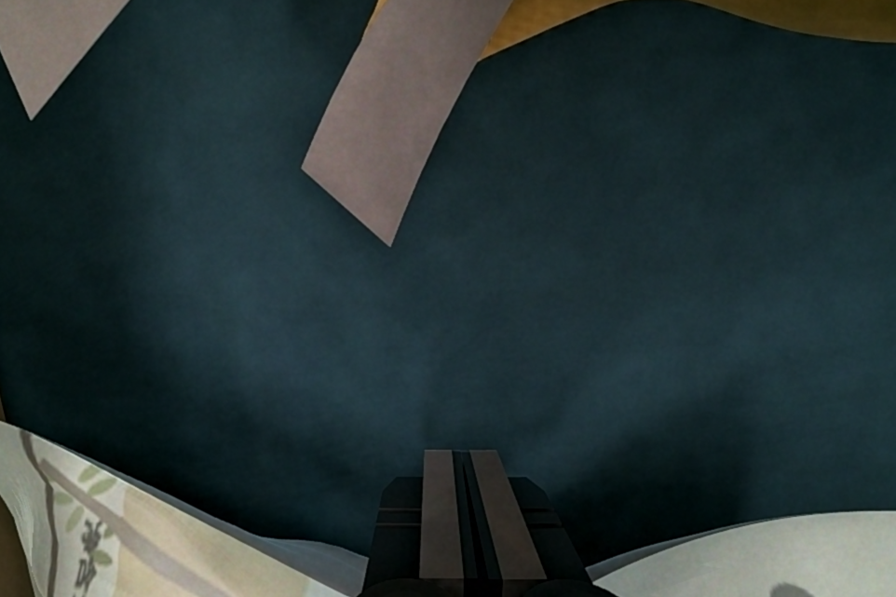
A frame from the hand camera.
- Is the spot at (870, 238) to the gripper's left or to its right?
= right
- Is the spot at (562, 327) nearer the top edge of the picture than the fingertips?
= yes
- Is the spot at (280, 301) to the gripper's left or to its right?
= left
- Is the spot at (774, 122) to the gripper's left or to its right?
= right
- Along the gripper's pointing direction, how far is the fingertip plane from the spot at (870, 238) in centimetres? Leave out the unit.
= 1.6
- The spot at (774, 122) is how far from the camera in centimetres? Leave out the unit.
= 8.3
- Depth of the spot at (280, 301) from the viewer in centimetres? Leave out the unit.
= 9.0
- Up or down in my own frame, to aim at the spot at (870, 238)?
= up
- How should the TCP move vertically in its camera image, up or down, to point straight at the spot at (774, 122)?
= up
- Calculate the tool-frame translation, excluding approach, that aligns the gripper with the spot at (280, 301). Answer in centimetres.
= 3.5 to the left, 3.7 up
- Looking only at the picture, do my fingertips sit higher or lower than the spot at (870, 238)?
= lower
